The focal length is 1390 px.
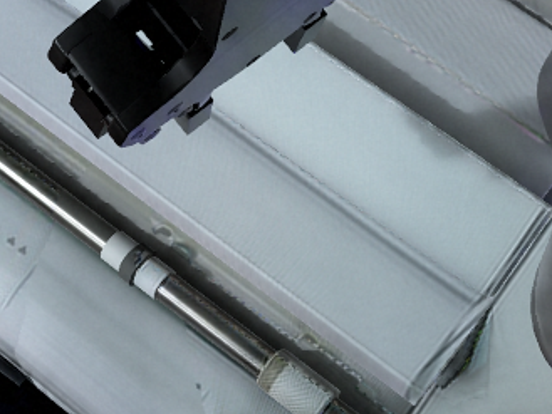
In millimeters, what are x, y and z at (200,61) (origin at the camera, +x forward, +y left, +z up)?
(269, 15, 28)

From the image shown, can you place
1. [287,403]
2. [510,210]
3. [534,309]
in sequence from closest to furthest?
[534,309] < [510,210] < [287,403]

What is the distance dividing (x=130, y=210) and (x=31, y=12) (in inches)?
4.16

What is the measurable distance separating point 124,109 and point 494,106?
19.2cm

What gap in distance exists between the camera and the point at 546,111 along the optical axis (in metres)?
0.15

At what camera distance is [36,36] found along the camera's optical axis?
0.45m

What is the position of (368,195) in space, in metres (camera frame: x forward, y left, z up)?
(0.425, -0.028, 0.004)

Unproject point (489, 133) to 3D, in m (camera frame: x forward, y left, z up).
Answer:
(0.435, -0.067, 0.023)

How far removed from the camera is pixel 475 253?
1.363 ft

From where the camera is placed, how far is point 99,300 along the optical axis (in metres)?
0.52

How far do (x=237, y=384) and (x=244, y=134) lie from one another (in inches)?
4.43

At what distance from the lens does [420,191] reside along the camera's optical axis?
0.42 metres

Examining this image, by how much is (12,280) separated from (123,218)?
0.05m

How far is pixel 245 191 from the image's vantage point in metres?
0.43

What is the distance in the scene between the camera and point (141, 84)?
274 millimetres

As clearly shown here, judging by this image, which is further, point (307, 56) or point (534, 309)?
point (307, 56)

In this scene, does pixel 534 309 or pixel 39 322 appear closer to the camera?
pixel 534 309

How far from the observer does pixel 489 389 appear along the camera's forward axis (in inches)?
16.51

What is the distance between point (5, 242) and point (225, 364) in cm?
9.8

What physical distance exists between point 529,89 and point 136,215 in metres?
0.17

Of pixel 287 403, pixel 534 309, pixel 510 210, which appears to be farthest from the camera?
pixel 287 403

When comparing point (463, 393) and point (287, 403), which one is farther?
point (287, 403)

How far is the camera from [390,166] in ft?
1.38
